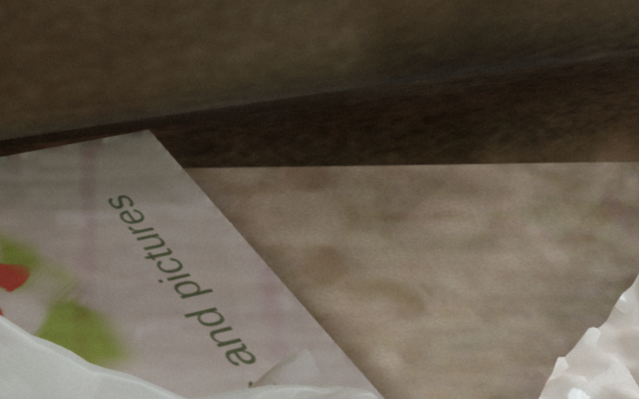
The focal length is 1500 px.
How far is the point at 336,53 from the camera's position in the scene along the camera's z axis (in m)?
0.325

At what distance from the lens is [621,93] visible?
47.5 cm

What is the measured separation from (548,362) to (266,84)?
0.098 metres

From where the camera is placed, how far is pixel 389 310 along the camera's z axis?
0.926 feet

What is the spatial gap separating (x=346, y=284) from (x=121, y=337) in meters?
0.050

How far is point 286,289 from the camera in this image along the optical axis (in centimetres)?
27.6

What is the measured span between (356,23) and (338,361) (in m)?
0.088

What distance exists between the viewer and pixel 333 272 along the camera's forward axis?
0.293 meters

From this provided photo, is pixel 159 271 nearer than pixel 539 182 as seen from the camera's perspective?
Yes

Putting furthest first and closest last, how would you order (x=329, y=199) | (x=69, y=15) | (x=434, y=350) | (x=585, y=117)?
(x=585, y=117) > (x=329, y=199) > (x=69, y=15) > (x=434, y=350)

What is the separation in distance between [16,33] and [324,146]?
0.193 metres

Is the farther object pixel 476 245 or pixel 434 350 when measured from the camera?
pixel 476 245

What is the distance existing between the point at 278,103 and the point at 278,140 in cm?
5.1

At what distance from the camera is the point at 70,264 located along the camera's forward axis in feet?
0.923

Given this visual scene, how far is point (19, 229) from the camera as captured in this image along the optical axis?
11.50 inches

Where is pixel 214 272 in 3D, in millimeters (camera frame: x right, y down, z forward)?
(-20, 14, 281)

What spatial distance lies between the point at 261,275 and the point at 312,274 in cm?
1.5

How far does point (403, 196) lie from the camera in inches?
12.64

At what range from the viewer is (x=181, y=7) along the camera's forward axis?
0.984ft

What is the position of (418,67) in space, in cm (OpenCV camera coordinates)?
(2.2, -3.0, 34.2)

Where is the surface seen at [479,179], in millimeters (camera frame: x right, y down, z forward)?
(35, -4, 329)

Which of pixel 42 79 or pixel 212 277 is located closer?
pixel 212 277

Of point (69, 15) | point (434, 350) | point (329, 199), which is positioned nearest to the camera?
point (434, 350)
